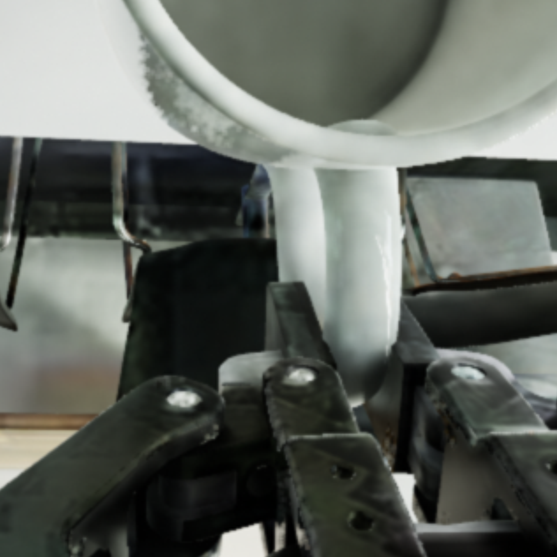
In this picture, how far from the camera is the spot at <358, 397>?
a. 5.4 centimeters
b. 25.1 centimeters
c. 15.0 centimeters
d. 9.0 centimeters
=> c. 15.0 centimeters
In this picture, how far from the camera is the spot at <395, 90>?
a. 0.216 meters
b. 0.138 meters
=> a. 0.216 meters
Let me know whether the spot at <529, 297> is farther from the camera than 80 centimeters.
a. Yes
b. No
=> a. Yes
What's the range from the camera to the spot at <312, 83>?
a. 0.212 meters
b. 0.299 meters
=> a. 0.212 meters
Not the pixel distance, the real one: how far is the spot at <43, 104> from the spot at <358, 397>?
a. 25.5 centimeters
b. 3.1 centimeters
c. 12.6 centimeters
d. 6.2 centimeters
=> a. 25.5 centimeters
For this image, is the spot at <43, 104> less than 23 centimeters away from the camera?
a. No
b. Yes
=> a. No
